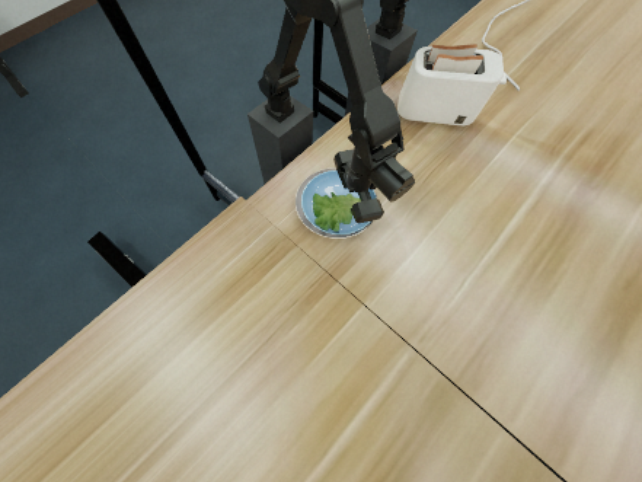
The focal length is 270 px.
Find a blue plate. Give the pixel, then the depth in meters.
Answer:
(318, 187), 0.755 meters

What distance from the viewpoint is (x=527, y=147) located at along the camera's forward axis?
86.4 cm

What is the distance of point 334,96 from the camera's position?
1594 mm

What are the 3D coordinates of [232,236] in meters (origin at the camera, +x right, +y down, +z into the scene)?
(-0.253, -0.013, 0.694)

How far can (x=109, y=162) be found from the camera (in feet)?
5.362

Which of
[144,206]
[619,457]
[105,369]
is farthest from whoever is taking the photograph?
[144,206]

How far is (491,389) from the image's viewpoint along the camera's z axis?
61.0 cm

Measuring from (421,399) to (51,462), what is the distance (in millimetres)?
765

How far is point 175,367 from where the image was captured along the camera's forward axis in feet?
1.848

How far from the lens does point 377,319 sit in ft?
2.111

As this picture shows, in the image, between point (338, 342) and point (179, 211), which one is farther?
point (179, 211)

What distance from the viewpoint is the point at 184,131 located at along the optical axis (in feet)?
3.506

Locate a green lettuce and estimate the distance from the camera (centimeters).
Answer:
(325, 220), 71.2 centimeters

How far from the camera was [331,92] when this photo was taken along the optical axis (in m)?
1.596

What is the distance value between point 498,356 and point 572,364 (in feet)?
0.457

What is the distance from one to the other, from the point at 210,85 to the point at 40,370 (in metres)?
2.106

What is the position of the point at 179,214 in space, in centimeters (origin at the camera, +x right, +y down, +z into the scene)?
(-89.1, -16.4, 152.1)

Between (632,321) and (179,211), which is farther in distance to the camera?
(179,211)

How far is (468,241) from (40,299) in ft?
6.631

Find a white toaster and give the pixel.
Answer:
(440, 89)
